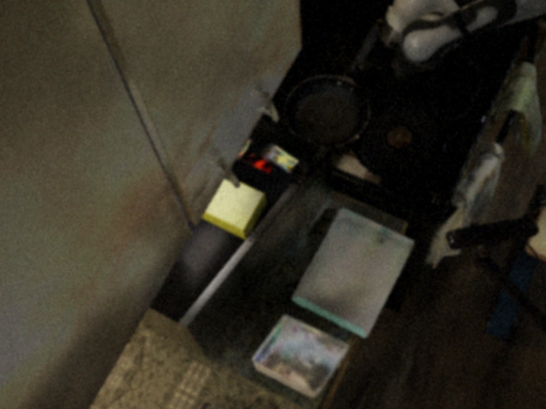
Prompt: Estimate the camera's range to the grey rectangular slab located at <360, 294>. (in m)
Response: I'd estimate 1.8 metres.

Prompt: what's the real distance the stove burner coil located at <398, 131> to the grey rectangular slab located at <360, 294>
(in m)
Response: It's about 0.4 metres.

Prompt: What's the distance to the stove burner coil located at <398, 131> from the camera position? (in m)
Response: Close to 1.9 metres.

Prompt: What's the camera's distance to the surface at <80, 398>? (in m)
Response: The surface at <80, 398> sits about 1.1 metres away.

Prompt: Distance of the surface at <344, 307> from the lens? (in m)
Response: Estimated at 1.7 metres.

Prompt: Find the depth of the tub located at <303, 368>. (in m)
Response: Maybe 1.6 metres.

